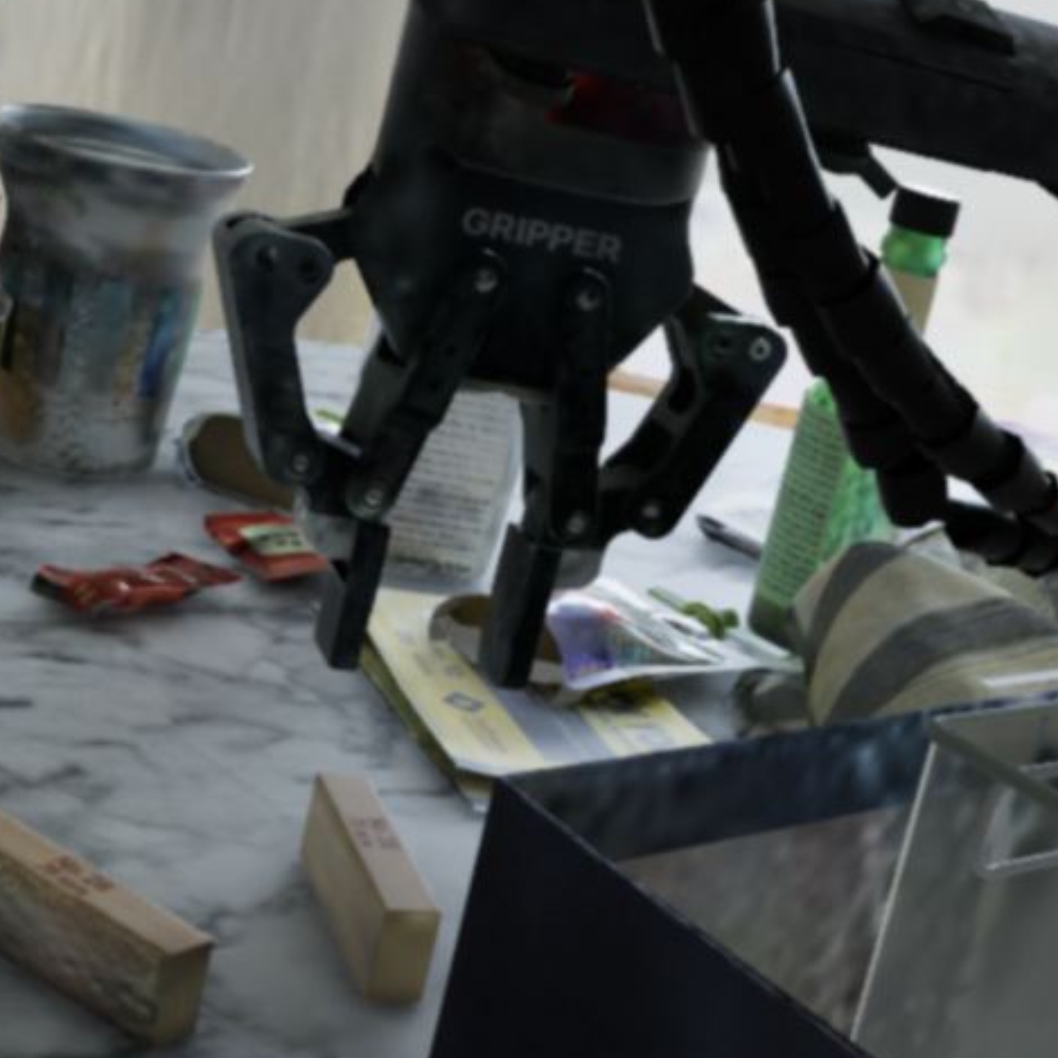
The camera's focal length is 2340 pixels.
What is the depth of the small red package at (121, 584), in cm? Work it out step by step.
Physical size ≈ 6.8 cm
Endpoints: (36, 594), (232, 572)
Size in the image = √((232 − 36)² + (594 − 572)²) = 197 px
Depth = focal length × physical size ÷ size in the image = 2340 × 6.8 ÷ 197 = 80.8 cm
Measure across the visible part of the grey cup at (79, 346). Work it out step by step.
Physical size ≈ 14.7 cm
Endpoints: (55, 471), (126, 115)
Size in the image = √((126 − 55)² + (471 − 115)²) = 363 px
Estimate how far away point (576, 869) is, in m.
0.397
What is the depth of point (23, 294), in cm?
85.6
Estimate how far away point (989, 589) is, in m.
0.751
